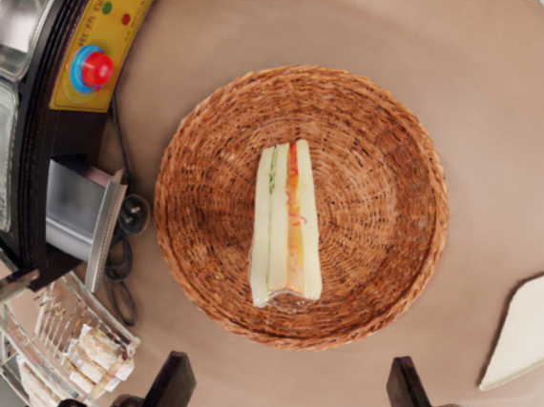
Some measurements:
| the wire rack at (107, 378) distance from viewpoint | 22 centimetres. |
| the sandwich at (284, 232) breadth | 5 centimetres. |
| larger camera distance the brown basket at (314, 77) or the white tray at (538, 333) | The white tray. |
